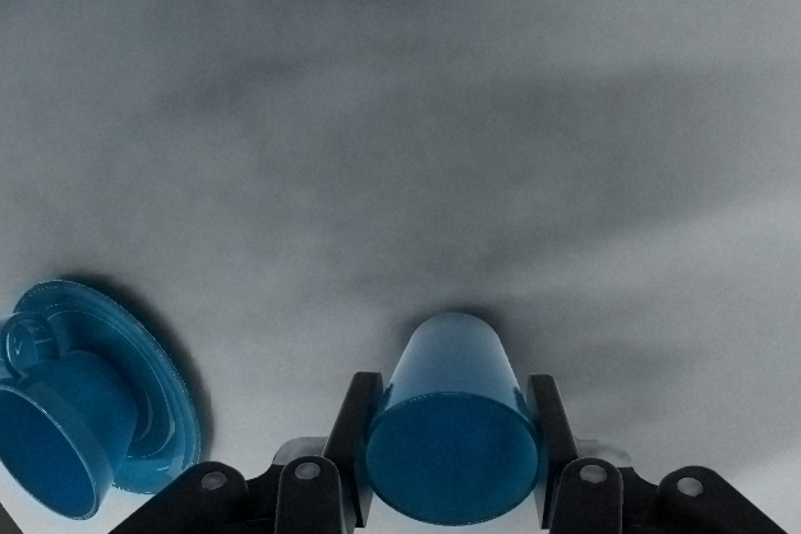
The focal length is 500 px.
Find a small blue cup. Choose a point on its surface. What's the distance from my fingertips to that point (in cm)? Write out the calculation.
Where the fingertips would meet: at (453, 399), depth: about 13.3 cm
Small blue cup: at (446, 422), depth: about 14.6 cm
Forward = object depth - fingertip depth = 14.6 - 13.3 = 1.3 cm
Right of the fingertips: about -0.2 cm
Down from the fingertips: about 1.1 cm
Total distance = sqrt(forward^2 + right^2 + down^2) = sqrt(1.3^2 + (-0.2)^2 + 1.1^2) = 1.7 cm
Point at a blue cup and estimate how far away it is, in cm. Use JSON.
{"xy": [70, 452], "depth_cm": 14.9}
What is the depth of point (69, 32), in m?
0.121
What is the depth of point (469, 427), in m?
0.144
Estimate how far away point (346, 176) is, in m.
0.139
